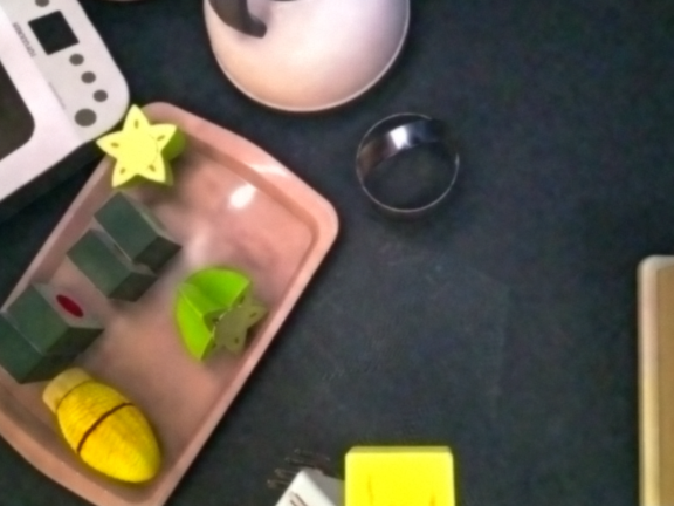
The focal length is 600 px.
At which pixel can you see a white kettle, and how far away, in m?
[281,36], 0.324 m

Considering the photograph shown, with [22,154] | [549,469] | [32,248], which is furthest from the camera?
[32,248]

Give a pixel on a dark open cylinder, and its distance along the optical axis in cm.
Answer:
(397, 141), 29.2 cm

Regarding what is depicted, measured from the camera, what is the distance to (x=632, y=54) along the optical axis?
0.36 m

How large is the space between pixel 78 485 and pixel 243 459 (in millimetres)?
94

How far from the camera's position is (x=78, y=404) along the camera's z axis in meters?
0.33

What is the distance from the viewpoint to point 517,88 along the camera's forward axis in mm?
364

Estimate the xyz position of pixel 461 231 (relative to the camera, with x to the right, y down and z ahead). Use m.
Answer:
(0.075, -0.013, 0.354)

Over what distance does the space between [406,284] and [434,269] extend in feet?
0.06

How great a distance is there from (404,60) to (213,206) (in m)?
0.15

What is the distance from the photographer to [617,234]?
1.123ft

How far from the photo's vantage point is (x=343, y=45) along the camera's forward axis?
12.92 inches

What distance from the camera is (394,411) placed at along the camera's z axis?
34.3cm

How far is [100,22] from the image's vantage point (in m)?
0.41

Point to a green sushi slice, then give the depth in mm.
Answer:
(40,310), 337 mm

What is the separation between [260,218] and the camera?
369 mm

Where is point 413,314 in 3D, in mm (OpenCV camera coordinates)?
(46, 36, 351)

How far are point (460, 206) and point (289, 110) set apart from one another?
118 millimetres

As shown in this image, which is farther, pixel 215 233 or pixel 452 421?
pixel 215 233

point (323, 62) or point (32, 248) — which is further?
point (32, 248)
